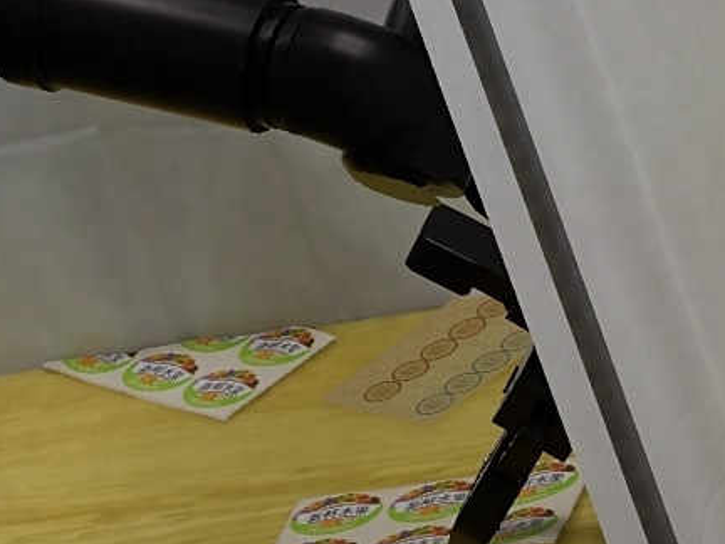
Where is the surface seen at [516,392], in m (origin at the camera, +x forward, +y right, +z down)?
(3.980, 0.098, 0.076)

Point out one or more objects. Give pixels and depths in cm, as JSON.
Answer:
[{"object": "beige sticker sheet", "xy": [420, 378], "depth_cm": 435.1}, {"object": "fruit sticker sheet", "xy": [348, 519], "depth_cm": 420.7}]

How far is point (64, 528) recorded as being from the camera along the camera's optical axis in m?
4.335

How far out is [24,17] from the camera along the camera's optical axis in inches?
144.72

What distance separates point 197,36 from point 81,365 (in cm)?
93.2

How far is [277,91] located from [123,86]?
0.102 m

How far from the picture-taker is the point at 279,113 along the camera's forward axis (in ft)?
11.919

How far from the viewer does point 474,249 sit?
156.32 inches

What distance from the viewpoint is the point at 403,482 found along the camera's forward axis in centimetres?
423.1

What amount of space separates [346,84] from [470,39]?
310 millimetres

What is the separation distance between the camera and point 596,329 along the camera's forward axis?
11.125 feet

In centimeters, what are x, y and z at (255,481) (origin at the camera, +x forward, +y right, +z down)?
(430.3, -7.3, 14.4)

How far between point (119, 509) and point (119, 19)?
745mm

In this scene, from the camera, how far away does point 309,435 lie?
4.335 metres

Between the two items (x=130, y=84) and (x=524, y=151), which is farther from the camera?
(x=130, y=84)

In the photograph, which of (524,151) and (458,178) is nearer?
(524,151)

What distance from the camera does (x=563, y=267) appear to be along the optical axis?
11.058 feet
